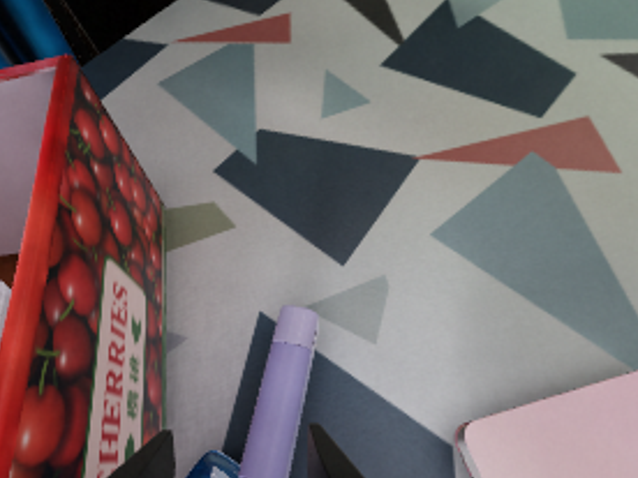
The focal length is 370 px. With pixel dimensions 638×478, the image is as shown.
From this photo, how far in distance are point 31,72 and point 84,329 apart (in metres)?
0.131

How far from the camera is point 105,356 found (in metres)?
0.138

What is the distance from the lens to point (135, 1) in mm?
632

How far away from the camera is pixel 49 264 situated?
0.115 meters

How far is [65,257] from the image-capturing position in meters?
0.126

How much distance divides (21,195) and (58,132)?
0.331 ft

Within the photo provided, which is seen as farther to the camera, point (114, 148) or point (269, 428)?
point (114, 148)

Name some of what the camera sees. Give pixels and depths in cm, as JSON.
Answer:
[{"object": "lavender tube", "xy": [287, 382], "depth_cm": 17.2}]

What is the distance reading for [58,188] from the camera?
0.432ft

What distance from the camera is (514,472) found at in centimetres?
16.5

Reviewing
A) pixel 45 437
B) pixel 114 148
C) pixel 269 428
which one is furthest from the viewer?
pixel 114 148

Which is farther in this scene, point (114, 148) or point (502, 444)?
point (114, 148)

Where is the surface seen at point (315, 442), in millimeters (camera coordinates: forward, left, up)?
(83, 2, -47)

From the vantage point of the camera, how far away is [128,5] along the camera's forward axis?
63.2 cm

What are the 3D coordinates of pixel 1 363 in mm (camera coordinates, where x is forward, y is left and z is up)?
(90, 90, -35)

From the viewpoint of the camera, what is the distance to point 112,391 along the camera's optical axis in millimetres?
138

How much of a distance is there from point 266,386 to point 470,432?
3.66 inches

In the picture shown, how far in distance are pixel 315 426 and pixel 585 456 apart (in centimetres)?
14.2
